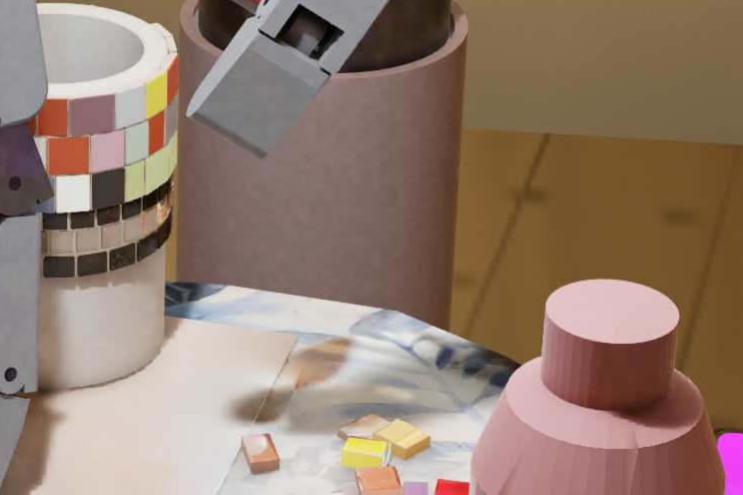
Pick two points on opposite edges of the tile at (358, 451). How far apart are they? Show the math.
True span ~ 2.1 cm
Edges: (341, 451), (390, 451)
Span in the image = 390 - 341 = 49 px
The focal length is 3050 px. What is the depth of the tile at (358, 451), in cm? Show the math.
Depth = focal length * true span / span in the image = 3050 * 2.1 / 49 = 130.7 cm
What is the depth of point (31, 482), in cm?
126.4
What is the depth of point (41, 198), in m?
1.219
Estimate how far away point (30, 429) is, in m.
1.302
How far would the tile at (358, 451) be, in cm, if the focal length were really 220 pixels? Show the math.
Depth = focal length * true span / span in the image = 220 * 2.1 / 49 = 9.4 cm
